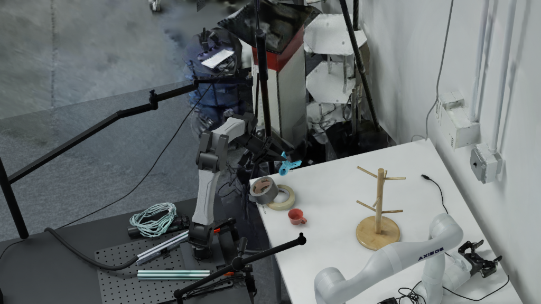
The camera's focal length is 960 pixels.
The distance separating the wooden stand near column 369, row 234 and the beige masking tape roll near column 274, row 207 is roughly 0.4 m.
